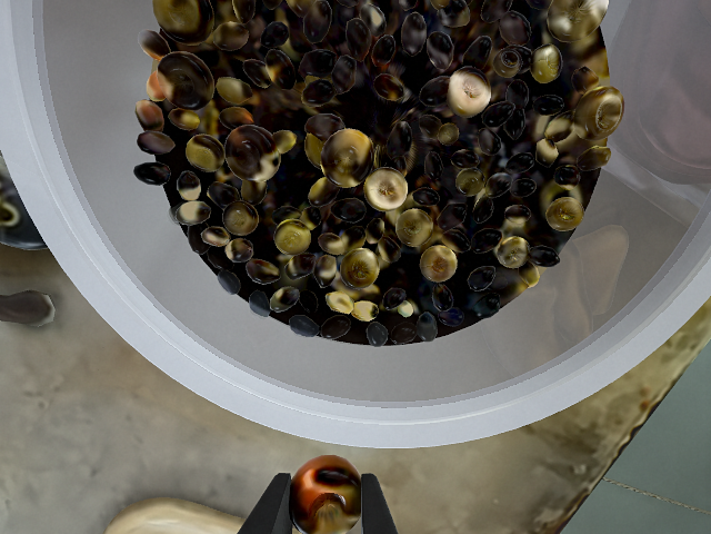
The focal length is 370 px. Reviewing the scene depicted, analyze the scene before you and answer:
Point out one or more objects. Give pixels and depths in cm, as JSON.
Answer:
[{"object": "metal fork", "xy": [31, 300], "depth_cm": 18.9}, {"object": "olive slice", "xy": [542, 68], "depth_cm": 11.9}]

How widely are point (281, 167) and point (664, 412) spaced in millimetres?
1676

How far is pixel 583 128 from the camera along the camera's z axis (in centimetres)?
12.6

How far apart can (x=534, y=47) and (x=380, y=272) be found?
0.324ft

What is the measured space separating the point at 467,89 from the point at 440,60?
0.51 inches

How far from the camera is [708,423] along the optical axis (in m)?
1.288

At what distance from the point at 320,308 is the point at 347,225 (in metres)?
0.035

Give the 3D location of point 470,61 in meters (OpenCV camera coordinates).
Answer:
(0.038, -0.068, 0.121)

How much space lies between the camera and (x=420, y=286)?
0.486ft

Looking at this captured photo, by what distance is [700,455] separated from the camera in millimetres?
1313

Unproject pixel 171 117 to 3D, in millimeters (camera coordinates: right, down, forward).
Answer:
(-62, -50, 124)

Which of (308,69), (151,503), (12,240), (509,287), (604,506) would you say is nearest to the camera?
(308,69)

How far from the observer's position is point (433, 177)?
13.3cm

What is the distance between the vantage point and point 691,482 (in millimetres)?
1334

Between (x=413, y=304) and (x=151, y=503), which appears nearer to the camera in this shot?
(x=413, y=304)

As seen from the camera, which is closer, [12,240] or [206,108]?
[206,108]

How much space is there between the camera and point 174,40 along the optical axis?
121mm

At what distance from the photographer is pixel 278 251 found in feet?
0.474
